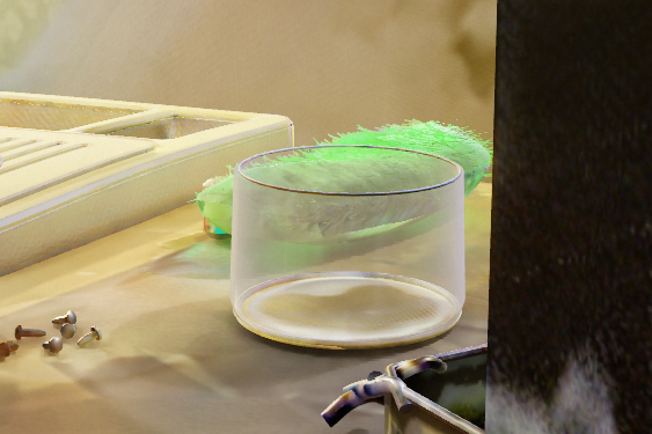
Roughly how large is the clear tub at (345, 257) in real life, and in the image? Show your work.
True size ≈ 10.7 cm
Edge pixels: (231, 247), (464, 247)
Size in pixels = 464 − 231 = 233 px
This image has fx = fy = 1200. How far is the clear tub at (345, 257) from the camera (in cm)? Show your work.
Depth = focal length × true size ÷ size in pixels = 1200 × 10.7 ÷ 233 = 55.1 cm
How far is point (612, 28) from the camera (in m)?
0.286
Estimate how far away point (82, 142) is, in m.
0.803
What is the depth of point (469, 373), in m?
0.438
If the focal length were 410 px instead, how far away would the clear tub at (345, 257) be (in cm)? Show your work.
Depth = focal length × true size ÷ size in pixels = 410 × 10.7 ÷ 233 = 18.8 cm
